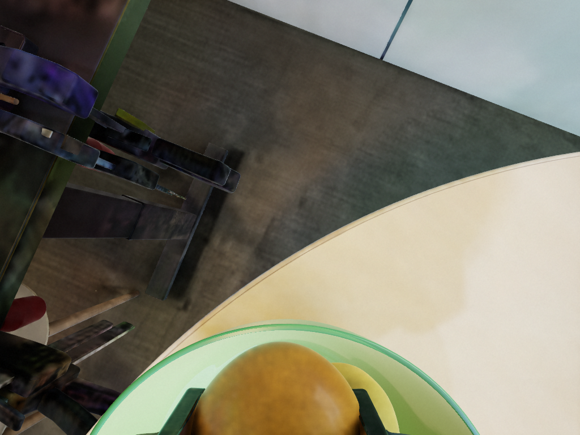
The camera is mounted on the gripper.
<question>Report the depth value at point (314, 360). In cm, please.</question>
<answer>approx. 12 cm</answer>
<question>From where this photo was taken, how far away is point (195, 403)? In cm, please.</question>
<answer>approx. 12 cm</answer>
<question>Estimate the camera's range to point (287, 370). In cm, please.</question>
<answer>approx. 11 cm</answer>
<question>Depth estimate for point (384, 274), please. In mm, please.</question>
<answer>approx. 204 mm</answer>
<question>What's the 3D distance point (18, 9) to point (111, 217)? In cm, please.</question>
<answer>approx. 44 cm</answer>
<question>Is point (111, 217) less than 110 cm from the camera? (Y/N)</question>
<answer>Y</answer>
